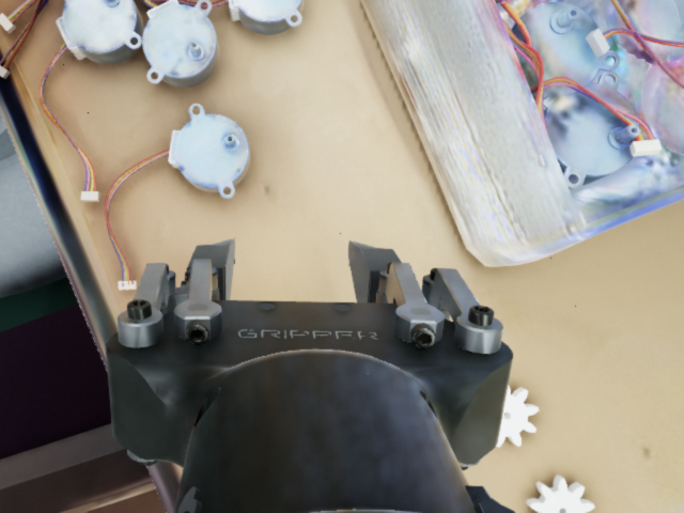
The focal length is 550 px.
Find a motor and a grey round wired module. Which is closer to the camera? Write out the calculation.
Motor: at (561, 74), depth ≈ 21.0 cm
Grey round wired module: at (210, 152), depth ≈ 27.3 cm
Compare the depths: 21.0 < 27.3
Closer: motor
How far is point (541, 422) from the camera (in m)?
0.289
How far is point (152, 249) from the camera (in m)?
0.289
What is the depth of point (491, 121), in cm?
22.7
